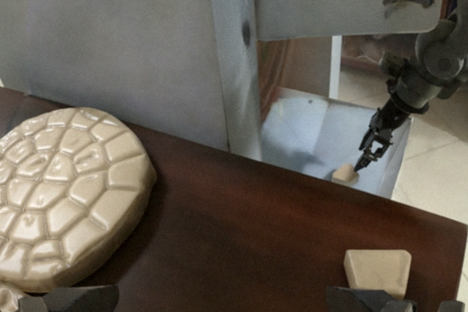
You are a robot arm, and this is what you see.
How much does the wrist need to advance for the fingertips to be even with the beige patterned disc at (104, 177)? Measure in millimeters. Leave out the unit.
253
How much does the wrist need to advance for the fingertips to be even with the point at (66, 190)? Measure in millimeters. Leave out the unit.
245
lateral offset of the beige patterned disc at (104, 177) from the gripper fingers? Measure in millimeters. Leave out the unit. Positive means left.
134
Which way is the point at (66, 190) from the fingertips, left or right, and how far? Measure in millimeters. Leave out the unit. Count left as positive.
176
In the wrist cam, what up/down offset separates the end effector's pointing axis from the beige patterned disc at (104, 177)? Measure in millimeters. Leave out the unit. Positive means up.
52
